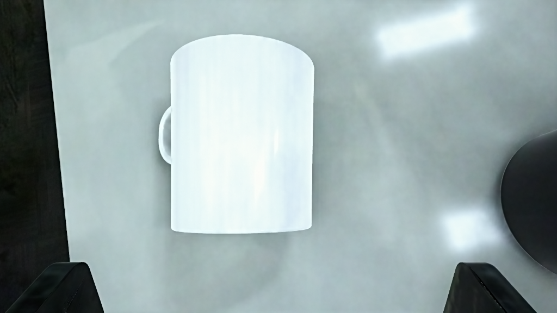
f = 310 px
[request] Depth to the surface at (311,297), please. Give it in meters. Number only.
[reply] 0.171
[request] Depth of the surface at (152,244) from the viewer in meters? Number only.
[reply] 0.183
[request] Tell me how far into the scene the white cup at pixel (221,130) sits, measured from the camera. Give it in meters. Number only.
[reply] 0.122
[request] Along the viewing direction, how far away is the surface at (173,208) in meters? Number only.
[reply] 0.133
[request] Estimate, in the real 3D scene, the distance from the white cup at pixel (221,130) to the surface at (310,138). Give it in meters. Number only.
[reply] 0.044
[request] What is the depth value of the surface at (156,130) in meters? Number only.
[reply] 0.198
